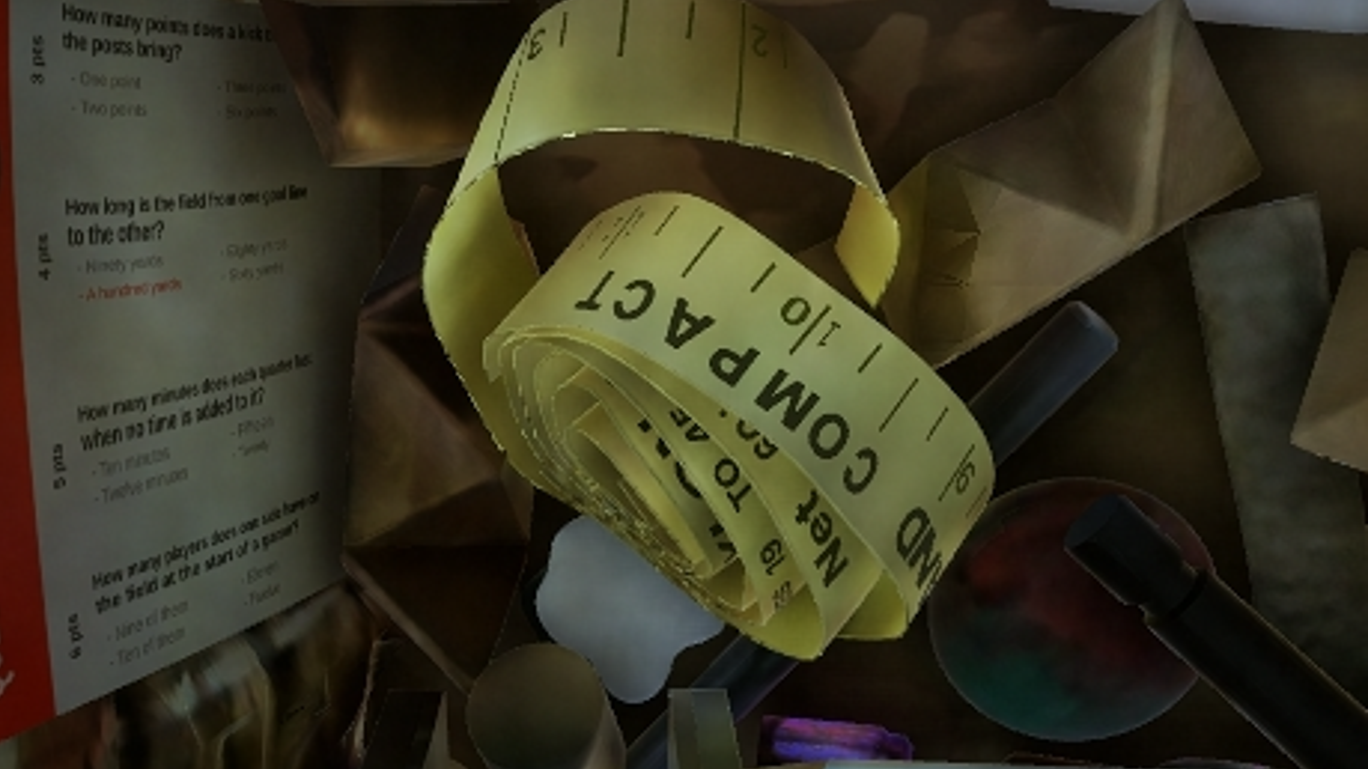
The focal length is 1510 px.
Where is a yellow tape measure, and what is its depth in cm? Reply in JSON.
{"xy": [815, 439], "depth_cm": 15.3}
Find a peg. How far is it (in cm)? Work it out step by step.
Location: (543, 764)
Edge pixels: (486, 765), (609, 703)
Apparent size = sqrt((609 - 486)^2 + (765 - 703)^2) = 138 px
Actual size: about 1.8 cm
Distance = focal length * actual size / apparent size = 1510 * 1.8 / 138 = 19.7 cm
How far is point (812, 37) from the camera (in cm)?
19.1
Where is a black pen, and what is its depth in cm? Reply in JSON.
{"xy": [1122, 555], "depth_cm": 16.1}
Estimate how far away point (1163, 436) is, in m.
0.186
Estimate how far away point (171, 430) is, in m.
0.176
